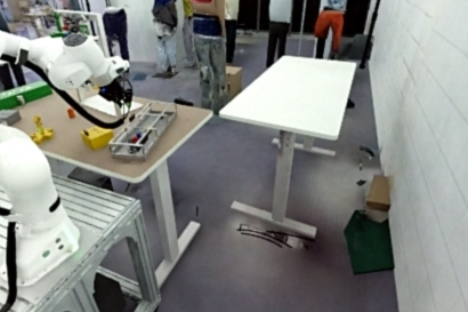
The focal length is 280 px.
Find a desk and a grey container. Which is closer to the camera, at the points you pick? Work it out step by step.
Desk: pixel (304, 100), depth ≈ 166.9 cm
Grey container: pixel (145, 120), depth ≈ 132.9 cm
Compare the depths: 132.9 < 166.9
Closer to the camera: grey container
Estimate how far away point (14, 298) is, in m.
0.741
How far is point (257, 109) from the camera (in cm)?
156.5
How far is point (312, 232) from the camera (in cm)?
181.6
